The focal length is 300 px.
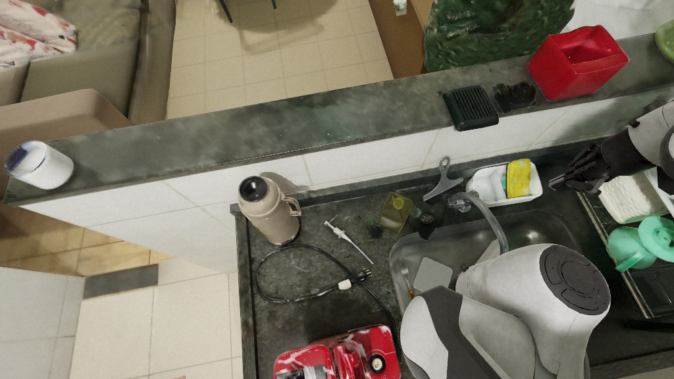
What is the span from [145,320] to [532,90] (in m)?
2.05

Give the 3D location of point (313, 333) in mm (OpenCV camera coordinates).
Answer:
(-60, 373, 762)

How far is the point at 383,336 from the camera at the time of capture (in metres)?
0.66

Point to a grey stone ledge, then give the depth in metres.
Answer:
(243, 142), 0.646 metres

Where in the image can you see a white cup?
(52, 174)

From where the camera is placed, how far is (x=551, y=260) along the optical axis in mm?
295

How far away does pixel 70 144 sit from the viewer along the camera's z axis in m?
0.67

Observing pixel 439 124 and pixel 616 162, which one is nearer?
pixel 616 162

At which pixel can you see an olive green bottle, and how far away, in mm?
(390, 218), 788 mm

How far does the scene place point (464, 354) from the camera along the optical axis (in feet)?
0.77

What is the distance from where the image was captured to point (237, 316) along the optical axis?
1647 millimetres

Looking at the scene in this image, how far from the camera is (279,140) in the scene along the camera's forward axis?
2.111 feet

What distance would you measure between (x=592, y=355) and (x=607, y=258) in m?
0.26

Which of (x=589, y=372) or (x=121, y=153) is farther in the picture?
(x=121, y=153)

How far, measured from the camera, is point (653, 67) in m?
0.67

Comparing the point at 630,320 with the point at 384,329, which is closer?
the point at 384,329

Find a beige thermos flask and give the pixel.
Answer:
(267, 220)

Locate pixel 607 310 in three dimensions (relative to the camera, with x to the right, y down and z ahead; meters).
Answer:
(0.255, 0.113, 0.277)

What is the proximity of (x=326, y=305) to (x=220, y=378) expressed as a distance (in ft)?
3.81

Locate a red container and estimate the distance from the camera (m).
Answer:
[564,68], 0.588 m

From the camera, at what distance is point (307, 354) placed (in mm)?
501

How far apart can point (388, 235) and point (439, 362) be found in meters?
0.60
